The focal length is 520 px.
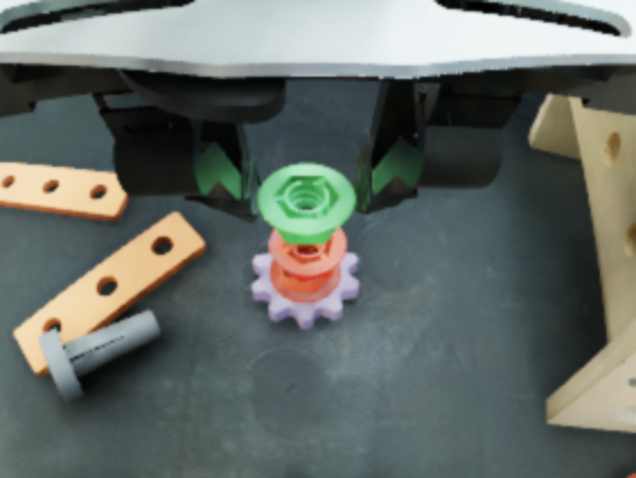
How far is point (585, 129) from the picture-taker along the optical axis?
0.244m

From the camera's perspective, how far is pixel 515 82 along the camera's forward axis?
0.097 metres

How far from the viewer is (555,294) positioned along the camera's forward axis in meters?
0.261

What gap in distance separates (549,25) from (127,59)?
6.8 centimetres

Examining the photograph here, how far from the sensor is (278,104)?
83 millimetres

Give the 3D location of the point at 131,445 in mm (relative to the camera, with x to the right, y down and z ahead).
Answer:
(-86, 89, 212)

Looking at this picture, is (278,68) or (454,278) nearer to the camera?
(278,68)

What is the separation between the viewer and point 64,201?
28.7cm

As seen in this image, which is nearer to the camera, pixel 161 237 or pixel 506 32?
pixel 506 32

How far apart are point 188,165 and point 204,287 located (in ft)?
0.512

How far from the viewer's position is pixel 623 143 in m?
0.197

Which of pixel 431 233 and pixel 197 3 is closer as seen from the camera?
pixel 197 3

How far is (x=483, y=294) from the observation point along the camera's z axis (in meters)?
0.260

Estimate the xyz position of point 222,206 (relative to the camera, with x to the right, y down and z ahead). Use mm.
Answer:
(-31, -11, 166)

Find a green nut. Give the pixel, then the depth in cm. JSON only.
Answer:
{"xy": [332, 195], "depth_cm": 18.9}

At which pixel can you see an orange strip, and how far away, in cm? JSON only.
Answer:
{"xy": [71, 197], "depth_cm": 28.9}

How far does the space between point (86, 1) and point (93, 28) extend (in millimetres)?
10

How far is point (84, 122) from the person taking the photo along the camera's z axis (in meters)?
0.337

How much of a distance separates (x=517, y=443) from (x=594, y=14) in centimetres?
19.3
